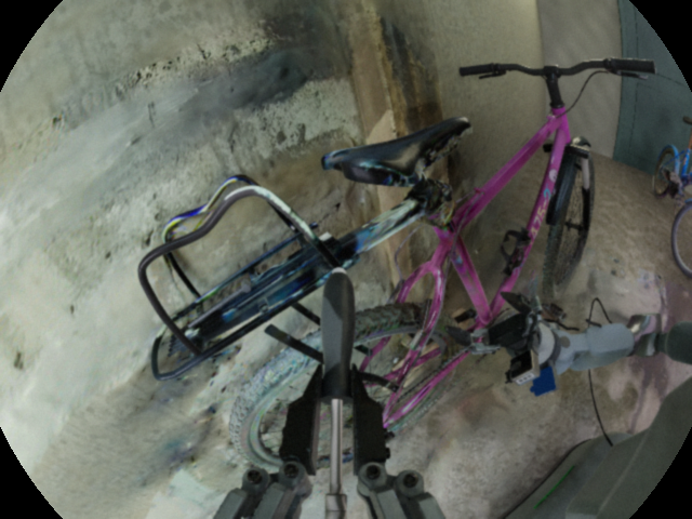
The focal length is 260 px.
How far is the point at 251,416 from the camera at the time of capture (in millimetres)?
407

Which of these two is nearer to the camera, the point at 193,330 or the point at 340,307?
the point at 340,307

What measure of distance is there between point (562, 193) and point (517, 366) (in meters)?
0.579

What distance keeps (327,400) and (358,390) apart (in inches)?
0.89

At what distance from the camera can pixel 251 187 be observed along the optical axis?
0.678 feet

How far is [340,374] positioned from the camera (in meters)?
0.126

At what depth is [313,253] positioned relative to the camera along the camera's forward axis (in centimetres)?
34.5

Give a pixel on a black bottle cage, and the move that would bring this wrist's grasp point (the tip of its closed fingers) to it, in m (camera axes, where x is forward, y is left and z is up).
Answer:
[520, 237], offset (0.469, -0.475, 0.117)

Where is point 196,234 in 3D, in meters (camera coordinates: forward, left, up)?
(0.207, 0.132, 0.022)

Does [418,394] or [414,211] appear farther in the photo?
[418,394]

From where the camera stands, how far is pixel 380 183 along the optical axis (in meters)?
0.285

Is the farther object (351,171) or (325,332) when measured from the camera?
(351,171)

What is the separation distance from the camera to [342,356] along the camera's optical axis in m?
0.135

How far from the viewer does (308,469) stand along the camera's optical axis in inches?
3.23

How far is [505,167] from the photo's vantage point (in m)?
0.460

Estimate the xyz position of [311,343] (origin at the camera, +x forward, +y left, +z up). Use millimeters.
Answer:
(406, 54, -134)

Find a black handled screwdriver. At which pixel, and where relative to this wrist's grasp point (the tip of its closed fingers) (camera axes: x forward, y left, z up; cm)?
(343, 316), offset (1.5, -0.3, 2.4)

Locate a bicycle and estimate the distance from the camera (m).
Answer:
[323, 251], 0.263 m

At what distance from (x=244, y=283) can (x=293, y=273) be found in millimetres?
65

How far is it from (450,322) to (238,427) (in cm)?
49.5
